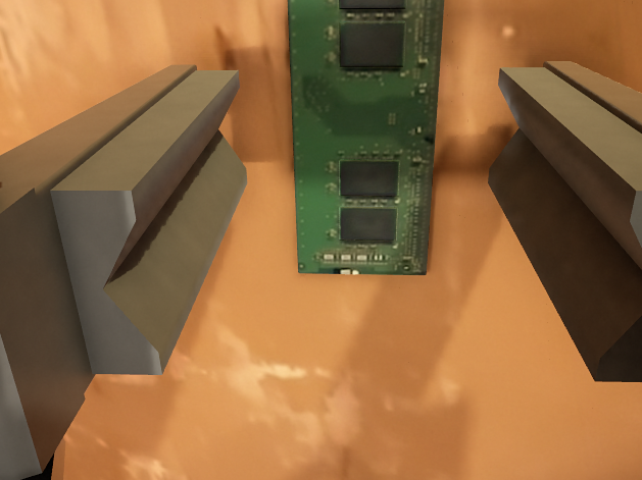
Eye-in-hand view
- Find the distance between the green ram module @ column 385, row 57 and the spot at pixel column 56, row 28. Roughly is fine. Use a full sentence.
- Measured point to point, the green ram module @ column 385, row 57 and the spot at pixel column 56, row 28 are 6 cm apart.
- farther from camera: the spot at pixel column 585, row 126 or the green ram module @ column 385, row 57? Use a full sentence.
- Between the spot at pixel column 585, row 126 and the green ram module @ column 385, row 57, the object deeper in the scene is the green ram module @ column 385, row 57.
- Determine the additional camera distance of the spot at pixel column 360, row 405 over the spot at pixel column 144, row 55. Roughly is fine. Use a full sentence.
- In this image, the spot at pixel column 360, row 405 is behind the spot at pixel column 144, row 55 by roughly 4 cm.
- Not the pixel distance, the real one: how far is the spot at pixel column 585, row 126 from the spot at pixel column 144, row 55? Roughly is fine. Use a full sentence.
- Between the spot at pixel column 585, row 126 and the spot at pixel column 144, row 55, the distance is 8 cm.
- What's the range from the camera to the spot at pixel column 155, row 245? Roughly is fine. Use a full sentence.
- The distance from the camera to the spot at pixel column 155, row 245 is 7 cm.
- I want to know how far the spot at pixel column 118, row 275 is from the camera. Roughly is fine. Use a full sentence.
- From the viewpoint of this photo, the spot at pixel column 118, row 275 is 6 cm away.
- What is the depth value of the spot at pixel column 157, row 243? Roughly is fine. Use a full sentence.
- The distance between the camera and the spot at pixel column 157, row 243 comes out to 7 cm.
